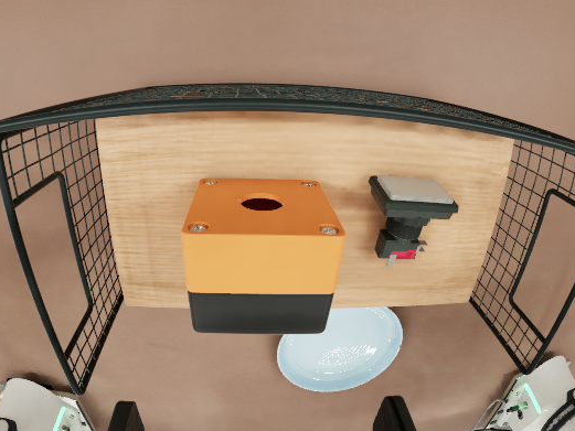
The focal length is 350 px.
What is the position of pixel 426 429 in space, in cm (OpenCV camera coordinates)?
(32.6, 46.1, 63.7)

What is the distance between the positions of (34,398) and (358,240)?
1.912ft

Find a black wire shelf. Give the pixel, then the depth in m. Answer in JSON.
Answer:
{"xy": [157, 124], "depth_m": 0.195}

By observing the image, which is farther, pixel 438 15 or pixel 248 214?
pixel 438 15

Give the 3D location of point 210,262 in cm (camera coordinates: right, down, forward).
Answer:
(-3.4, 2.1, 15.1)

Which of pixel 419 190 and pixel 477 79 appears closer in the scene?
pixel 419 190

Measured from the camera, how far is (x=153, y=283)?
0.780 feet

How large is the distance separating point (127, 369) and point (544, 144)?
58.3cm

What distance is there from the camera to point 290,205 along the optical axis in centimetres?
17.9

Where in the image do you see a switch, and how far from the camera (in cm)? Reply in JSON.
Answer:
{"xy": [403, 221], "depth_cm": 20.6}

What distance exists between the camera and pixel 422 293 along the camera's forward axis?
10.49 inches

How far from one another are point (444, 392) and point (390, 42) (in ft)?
2.018

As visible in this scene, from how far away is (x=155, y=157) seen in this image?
0.203 m

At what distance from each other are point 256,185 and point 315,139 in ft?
0.151

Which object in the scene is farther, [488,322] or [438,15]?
[438,15]

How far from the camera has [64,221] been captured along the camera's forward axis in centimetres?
37.3

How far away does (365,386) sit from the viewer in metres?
0.543

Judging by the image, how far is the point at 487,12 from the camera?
1.074 ft

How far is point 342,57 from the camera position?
0.340 metres
